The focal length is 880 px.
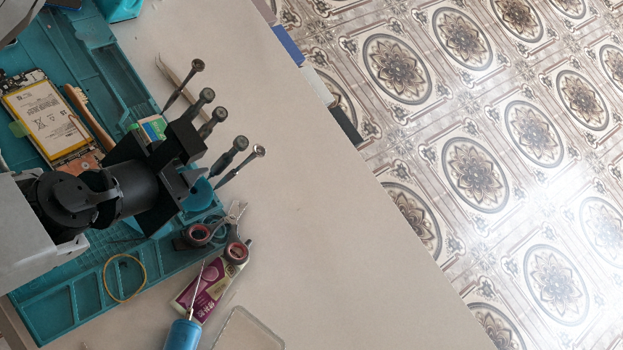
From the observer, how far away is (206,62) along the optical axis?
4.009 feet

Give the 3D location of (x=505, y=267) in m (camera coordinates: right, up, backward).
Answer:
(0.564, -0.268, -2.564)

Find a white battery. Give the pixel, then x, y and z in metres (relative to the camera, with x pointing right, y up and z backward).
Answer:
(32, 104), at (-0.325, 0.082, -1.016)

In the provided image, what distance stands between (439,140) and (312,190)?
1.53 metres

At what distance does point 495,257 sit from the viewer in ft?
8.40

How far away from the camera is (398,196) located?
245.9 centimetres

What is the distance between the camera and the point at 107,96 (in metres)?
1.09

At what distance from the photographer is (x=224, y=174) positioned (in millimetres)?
1141

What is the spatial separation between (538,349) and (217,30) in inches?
62.60

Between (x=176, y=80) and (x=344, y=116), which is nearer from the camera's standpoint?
(x=176, y=80)

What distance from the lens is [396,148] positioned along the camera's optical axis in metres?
2.56

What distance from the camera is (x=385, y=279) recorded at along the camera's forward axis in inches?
47.56

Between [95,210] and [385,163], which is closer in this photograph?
[95,210]

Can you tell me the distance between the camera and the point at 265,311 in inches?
42.15

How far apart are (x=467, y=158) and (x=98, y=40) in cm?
177.5

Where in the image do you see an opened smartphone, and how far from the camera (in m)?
(89,154), 1.026 m

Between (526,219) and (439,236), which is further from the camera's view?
(526,219)

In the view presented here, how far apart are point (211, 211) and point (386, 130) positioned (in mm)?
1537

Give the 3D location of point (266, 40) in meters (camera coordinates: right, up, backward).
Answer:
(-0.067, 0.202, -1.314)
